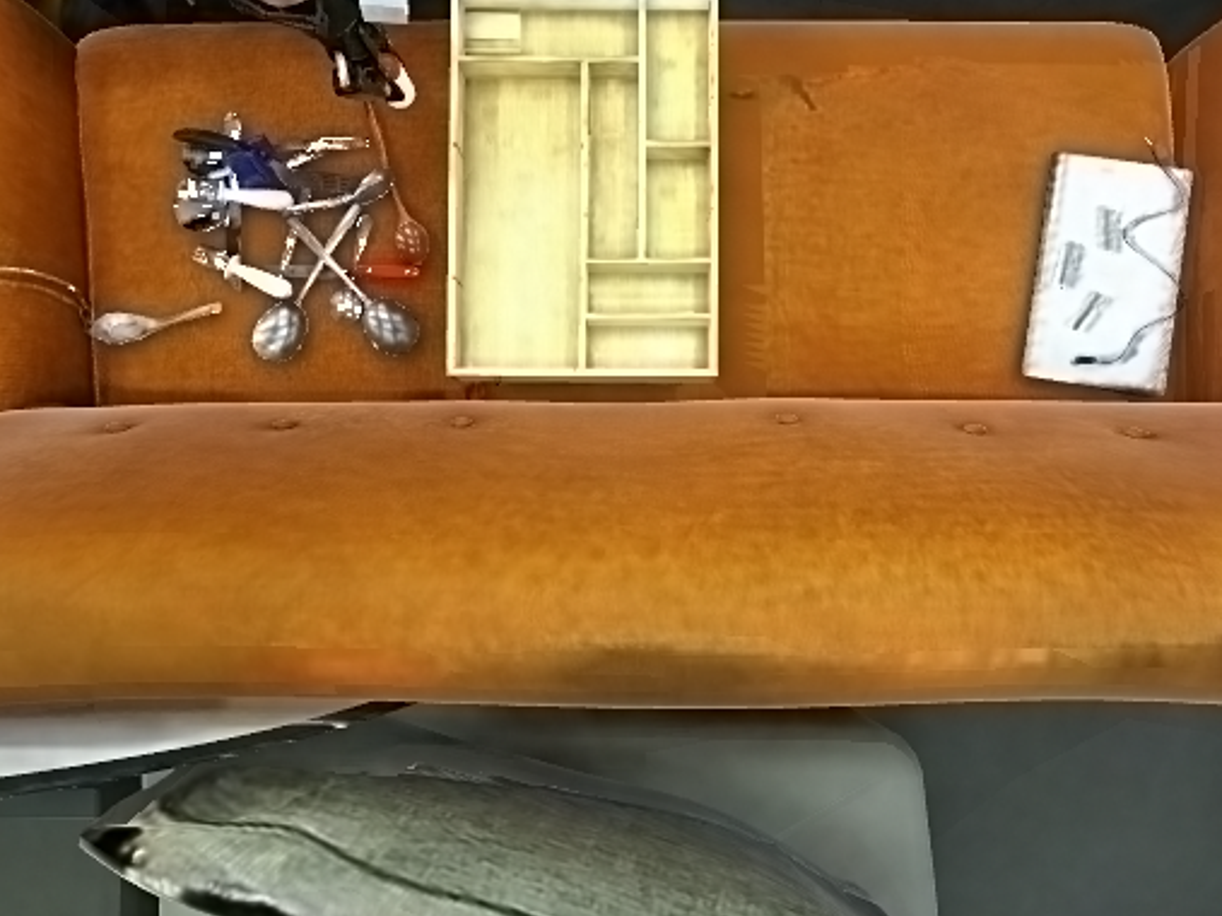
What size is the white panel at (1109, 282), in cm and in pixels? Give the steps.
True size ≈ 30.6 cm
Edges: (1095, 388), (1127, 161)
Size in the image = √((1127 - 1095)² + (388 - 161)²) = 229 px
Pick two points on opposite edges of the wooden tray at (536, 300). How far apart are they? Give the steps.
True size ≈ 30.4 cm
Edges: (448, 191), (717, 191)
Size in the image = 717 - 448 = 269 px
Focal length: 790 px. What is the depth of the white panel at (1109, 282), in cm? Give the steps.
Depth = focal length · true size / size in the image = 790 · 30.6 / 229 = 105.6 cm
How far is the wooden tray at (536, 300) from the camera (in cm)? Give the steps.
Depth = focal length · true size / size in the image = 790 · 30.4 / 269 = 89.3 cm
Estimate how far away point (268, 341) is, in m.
1.026
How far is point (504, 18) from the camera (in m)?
0.923
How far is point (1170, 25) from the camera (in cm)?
153.7
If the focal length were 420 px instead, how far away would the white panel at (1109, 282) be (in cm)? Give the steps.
Depth = focal length · true size / size in the image = 420 · 30.6 / 229 = 56.1 cm
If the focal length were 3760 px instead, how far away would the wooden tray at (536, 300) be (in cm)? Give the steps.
Depth = focal length · true size / size in the image = 3760 · 30.4 / 269 = 424.9 cm
